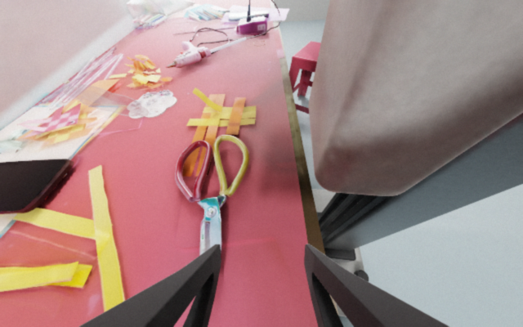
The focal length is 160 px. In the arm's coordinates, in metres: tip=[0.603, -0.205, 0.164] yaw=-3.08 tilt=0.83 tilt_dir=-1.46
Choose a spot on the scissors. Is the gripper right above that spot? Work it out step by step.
Scissors: at (213, 203)
Spot straight below the gripper: (266, 265)
Gap right in the picture ~ -0.063 m
Gap up in the picture ~ 0.063 m
Picture right, in the arm's axes = (cos(yaw), sin(yaw)) = (cos(-3.08), sin(-3.08)) = (-0.998, -0.062)
Picture up, in the arm's axes = (-sin(yaw), cos(yaw)) = (0.062, -0.998)
Move = gap right * picture right + gap up * picture up = -0.063 * (-0.998, -0.062) + 0.063 * (0.062, -0.998) = (0.067, -0.059) m
Target = tip + move = (0.603, -0.205) + (0.067, -0.059) = (0.670, -0.264) m
Distance to move = sqrt(0.067**2 + (-0.059)**2) = 0.089 m
Lined up (within 0.02 m)? 0.089 >= 0.02, so no
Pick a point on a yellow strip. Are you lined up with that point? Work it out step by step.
Yellow strip: at (82, 273)
Spot straight below the gripper: (266, 265)
Gap right in the picture ~ -0.197 m
Gap up in the picture ~ -0.008 m
Picture right, in the arm's axes = (cos(yaw), sin(yaw)) = (cos(-3.08), sin(-3.08)) = (-0.998, -0.062)
Picture up, in the arm's axes = (-sin(yaw), cos(yaw)) = (0.062, -0.998)
Move = gap right * picture right + gap up * picture up = -0.197 * (-0.998, -0.062) + (-0.008) * (0.062, -0.998) = (0.196, 0.020) m
Target = tip + move = (0.603, -0.205) + (0.196, 0.020) = (0.799, -0.185) m
Distance to move = sqrt(0.196**2 + 0.020**2) = 0.197 m
Lined up (within 0.02 m)? 0.197 >= 0.02, so no
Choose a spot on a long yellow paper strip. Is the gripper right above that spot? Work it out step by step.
Long yellow paper strip: at (110, 294)
Spot straight below the gripper: (266, 265)
Gap right in the picture ~ -0.156 m
Gap up in the picture ~ -0.025 m
Picture right, in the arm's axes = (cos(yaw), sin(yaw)) = (cos(-3.08), sin(-3.08)) = (-0.998, -0.062)
Picture up, in the arm's axes = (-sin(yaw), cos(yaw)) = (0.062, -0.998)
Move = gap right * picture right + gap up * picture up = -0.156 * (-0.998, -0.062) + (-0.025) * (0.062, -0.998) = (0.154, 0.035) m
Target = tip + move = (0.603, -0.205) + (0.154, 0.035) = (0.757, -0.170) m
Distance to move = sqrt(0.154**2 + 0.035**2) = 0.158 m
Lined up (within 0.02 m)? 0.158 >= 0.02, so no
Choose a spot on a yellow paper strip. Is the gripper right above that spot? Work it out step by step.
Yellow paper strip: at (33, 217)
Spot straight below the gripper: (266, 265)
Gap right in the picture ~ -0.309 m
Gap up in the picture ~ 0.054 m
Picture right, in the arm's axes = (cos(yaw), sin(yaw)) = (cos(-3.08), sin(-3.08)) = (-0.998, -0.062)
Picture up, in the arm's axes = (-sin(yaw), cos(yaw)) = (0.062, -0.998)
Move = gap right * picture right + gap up * picture up = -0.309 * (-0.998, -0.062) + 0.054 * (0.062, -0.998) = (0.312, -0.035) m
Target = tip + move = (0.603, -0.205) + (0.312, -0.035) = (0.915, -0.240) m
Distance to move = sqrt(0.312**2 + (-0.035)**2) = 0.314 m
Lined up (within 0.02 m)? 0.314 >= 0.02, so no
